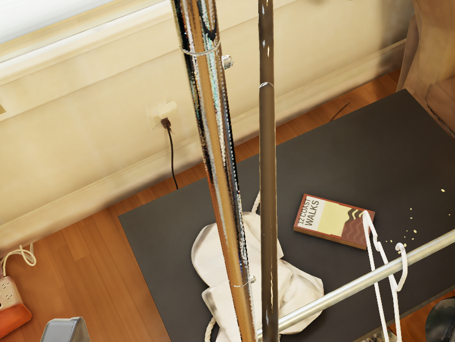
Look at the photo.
Is the pointing axis of your fingers within 3.8 centimetres of the metal clothes rack located at <206, 87>?
Answer: nope
how far do I still have to push forward to be even with the metal clothes rack located at <206, 87>
Give it in centimeters. Just the number.
Answer: 21.2
How much do the fingers need to go left or right to get in line with the spot at <198, 17>? Give it in centimeters. Just the number. Use signs: + is right.
Answer: -3.6
What's the distance between the gripper's fingertips and the spot at <218, 227>? Give it in centimeters. Just the number.
Answer: 36.5
Do I correct left or right to get aligned with the spot at <196, 114>?
Answer: left
Report the distance the spot at <198, 17> lies ahead of the fingertips along the gripper's heading. Give it in centimeters. Just the number.
Answer: 19.5
What forward advance puts the fingertips level with the spot at <196, 114>? Give it in centimeters. Just the number.
Answer: 22.4
